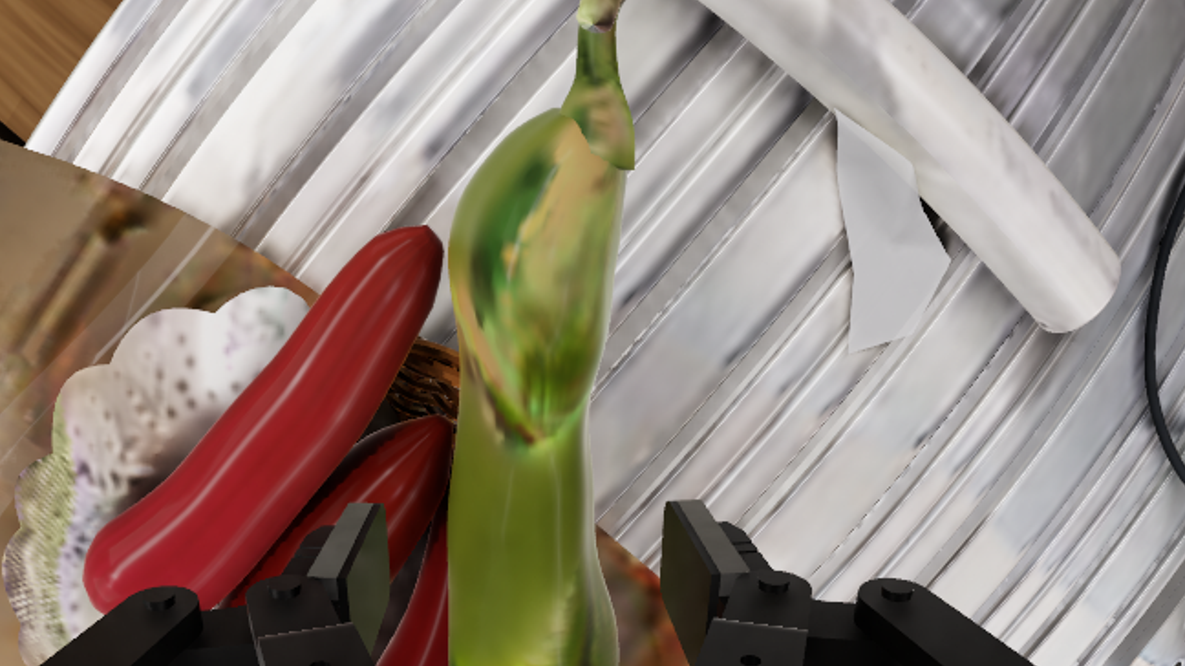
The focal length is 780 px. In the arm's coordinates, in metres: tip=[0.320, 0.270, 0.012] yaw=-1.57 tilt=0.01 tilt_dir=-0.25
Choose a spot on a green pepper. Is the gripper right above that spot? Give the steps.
Green pepper: pixel (503, 518)
Where the gripper would land: (522, 498)
Gap right in the picture ≈ -0.005 m
Gap up in the picture ≈ -0.006 m
Picture right, in the arm's axes = (cos(yaw), sin(yaw)) = (cos(-1.57), sin(-1.57)) = (0.001, -1.000)
Picture up, in the arm's axes = (-sin(yaw), cos(yaw)) = (1.000, 0.001)
Move = gap right · picture right + gap up · picture up = -0.005 · (0.001, -1.000) + (-0.006) · (1.000, 0.001) = (-0.006, 0.005) m
Target = tip + move = (0.320, 0.270) + (-0.006, 0.005) = (0.314, 0.275) m
Distance to move = √((-0.006)² + 0.005²) = 0.008 m
Lined up (within 0.02 m)? 0.008 < 0.02, so yes
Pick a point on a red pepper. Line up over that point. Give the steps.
Red pepper: pixel (344, 383)
Where the gripper would land: (522, 498)
Gap right in the picture ≈ -0.046 m
Gap up in the picture ≈ 0.024 m
Picture right, in the arm's axes = (cos(yaw), sin(yaw)) = (cos(-1.57), sin(-1.57)) = (0.001, -1.000)
Picture up, in the arm's axes = (-sin(yaw), cos(yaw)) = (1.000, 0.001)
Move = gap right · picture right + gap up · picture up = -0.046 · (0.001, -1.000) + 0.024 · (1.000, 0.001) = (0.024, 0.046) m
Target = tip + move = (0.320, 0.270) + (0.024, 0.046) = (0.344, 0.316) m
Distance to move = √(0.024² + 0.046²) = 0.052 m
Lined up to begin with (within 0.02 m)? 0.052 ≥ 0.02, so no
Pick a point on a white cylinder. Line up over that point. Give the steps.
White cylinder: pixel (814, 39)
Where the gripper would land: (522, 498)
Gap right in the picture ≈ 0.087 m
Gap up in the picture ≈ 0.122 m
Picture right, in the arm's axes = (cos(yaw), sin(yaw)) = (cos(-1.57), sin(-1.57)) = (0.001, -1.000)
Picture up, in the arm's axes = (-sin(yaw), cos(yaw)) = (1.000, 0.001)
Move = gap right · picture right + gap up · picture up = 0.087 · (0.001, -1.000) + 0.122 · (1.000, 0.001) = (0.122, -0.087) m
Target = tip + move = (0.320, 0.270) + (0.122, -0.087) = (0.442, 0.183) m
Distance to move = √(0.122² + (-0.087)²) = 0.150 m
Lined up to begin with (within 0.02 m)? 0.150 ≥ 0.02, so no
